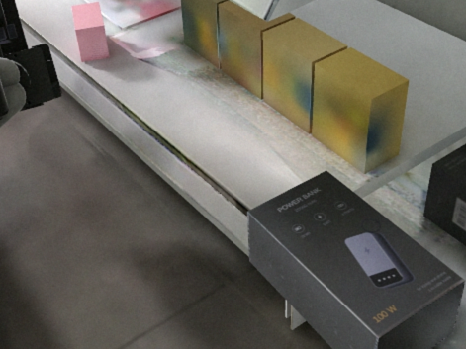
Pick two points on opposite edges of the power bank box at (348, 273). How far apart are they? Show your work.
Physical size ≈ 20.0 cm
Edge pixels: (260, 204), (437, 344)
Size in pixels = √((437 - 260)² + (344 - 204)²) = 226 px
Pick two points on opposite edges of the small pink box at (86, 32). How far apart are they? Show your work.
Physical size ≈ 4.1 cm
Edge pixels: (76, 34), (104, 29)
Size in pixels = √((104 - 76)² + (34 - 29)²) = 28 px
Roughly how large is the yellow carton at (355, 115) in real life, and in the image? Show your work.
Physical size ≈ 12.8 cm
Edge pixels: (349, 163), (364, 55)
Size in pixels = √((364 - 349)² + (163 - 55)²) = 109 px
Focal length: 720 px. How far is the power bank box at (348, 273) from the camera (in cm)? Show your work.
Distance from the camera = focal length · physical size / size in pixels = 720 · 20.0 / 226 = 63.7 cm
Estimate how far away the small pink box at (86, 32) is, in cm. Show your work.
Distance from the camera = focal length · physical size / size in pixels = 720 · 4.1 / 28 = 105.4 cm
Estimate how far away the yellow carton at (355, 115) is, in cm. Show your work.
Distance from the camera = focal length · physical size / size in pixels = 720 · 12.8 / 109 = 84.6 cm
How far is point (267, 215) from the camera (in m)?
0.685
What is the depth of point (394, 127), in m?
0.820
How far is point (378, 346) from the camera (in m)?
0.574
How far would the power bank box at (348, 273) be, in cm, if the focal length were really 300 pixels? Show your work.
Distance from the camera = focal length · physical size / size in pixels = 300 · 20.0 / 226 = 26.5 cm
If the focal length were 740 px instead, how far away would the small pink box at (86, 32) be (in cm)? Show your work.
Distance from the camera = focal length · physical size / size in pixels = 740 · 4.1 / 28 = 108.4 cm
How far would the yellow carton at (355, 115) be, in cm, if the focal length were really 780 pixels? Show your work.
Distance from the camera = focal length · physical size / size in pixels = 780 · 12.8 / 109 = 91.6 cm
